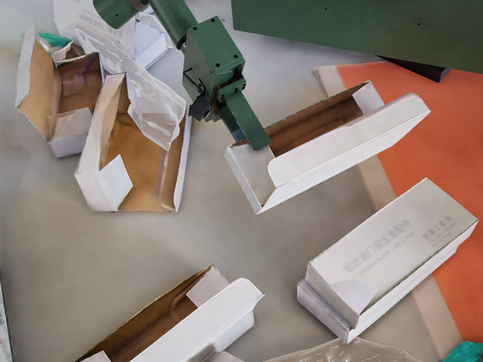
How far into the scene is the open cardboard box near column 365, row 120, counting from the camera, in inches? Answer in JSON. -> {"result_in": 26.5}
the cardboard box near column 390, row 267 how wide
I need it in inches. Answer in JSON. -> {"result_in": 3.9}
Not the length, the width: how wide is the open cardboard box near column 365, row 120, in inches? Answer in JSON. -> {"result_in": 3.8}
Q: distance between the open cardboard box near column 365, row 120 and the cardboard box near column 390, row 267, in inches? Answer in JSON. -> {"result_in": 7.4}
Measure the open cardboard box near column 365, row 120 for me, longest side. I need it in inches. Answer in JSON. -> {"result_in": 9.4}
